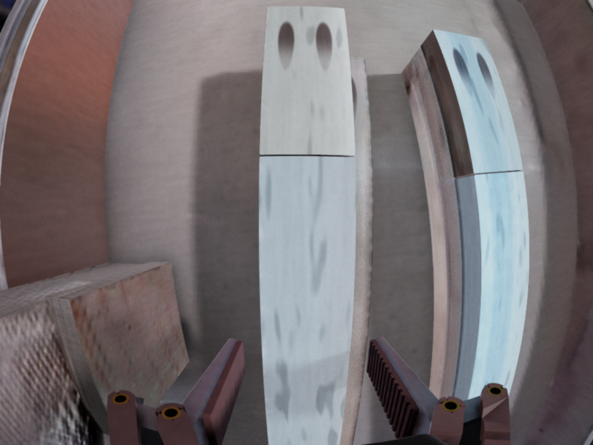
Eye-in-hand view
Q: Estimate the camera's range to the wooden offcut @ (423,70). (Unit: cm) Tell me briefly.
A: The distance from the camera to the wooden offcut @ (423,70) is 13.9 centimetres.
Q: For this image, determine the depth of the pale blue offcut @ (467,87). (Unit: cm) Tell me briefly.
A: The pale blue offcut @ (467,87) sits 11.2 centimetres from the camera.
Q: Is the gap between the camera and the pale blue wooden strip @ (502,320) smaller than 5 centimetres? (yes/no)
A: No.
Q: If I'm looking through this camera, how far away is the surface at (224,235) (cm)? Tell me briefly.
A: The range from the camera to the surface at (224,235) is 17.6 centimetres.
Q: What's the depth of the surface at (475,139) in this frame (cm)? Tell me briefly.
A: In camera coordinates, the surface at (475,139) has a depth of 11.3 centimetres.
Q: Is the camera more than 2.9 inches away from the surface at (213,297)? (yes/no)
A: Yes.
